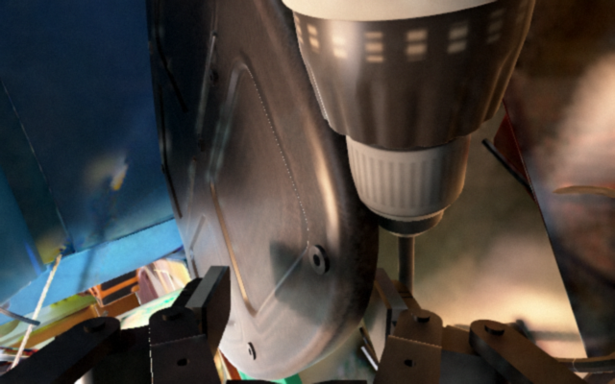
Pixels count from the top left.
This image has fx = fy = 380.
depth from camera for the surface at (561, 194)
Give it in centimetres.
10.4cm
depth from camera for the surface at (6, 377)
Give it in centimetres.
8.0cm
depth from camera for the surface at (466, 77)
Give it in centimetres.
6.6cm
